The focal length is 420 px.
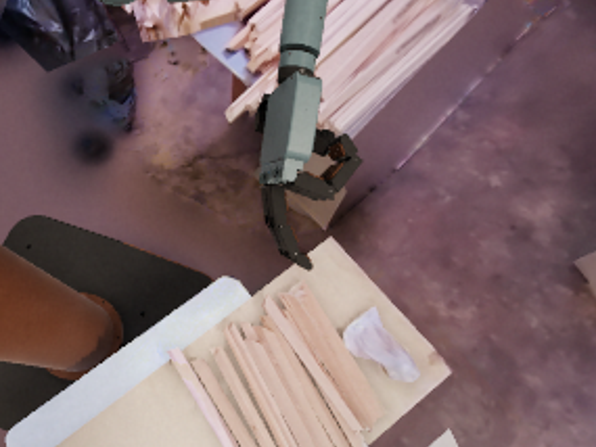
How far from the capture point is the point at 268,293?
0.732 m

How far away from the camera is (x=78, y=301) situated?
2.224ft

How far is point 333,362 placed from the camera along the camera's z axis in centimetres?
71.3

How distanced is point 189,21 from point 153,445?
826 mm

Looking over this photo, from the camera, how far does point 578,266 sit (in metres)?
1.329

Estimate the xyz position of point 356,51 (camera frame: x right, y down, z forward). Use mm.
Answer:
(91, -306, 899)

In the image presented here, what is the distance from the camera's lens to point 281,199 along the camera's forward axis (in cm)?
53.0

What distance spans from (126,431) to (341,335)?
420mm

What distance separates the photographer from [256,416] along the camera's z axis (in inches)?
25.92

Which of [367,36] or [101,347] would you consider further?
[367,36]

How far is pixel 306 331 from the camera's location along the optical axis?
730mm

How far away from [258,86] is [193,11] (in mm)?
204

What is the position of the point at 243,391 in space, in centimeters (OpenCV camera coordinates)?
(-10.5, 30.2, 67.3)

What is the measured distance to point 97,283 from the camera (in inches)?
34.86

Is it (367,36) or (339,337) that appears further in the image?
(367,36)

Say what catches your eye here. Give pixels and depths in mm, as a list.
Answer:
- box (212,40): 923 mm
- pale wooden strip (218,420): 647 mm

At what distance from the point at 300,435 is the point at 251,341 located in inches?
6.97
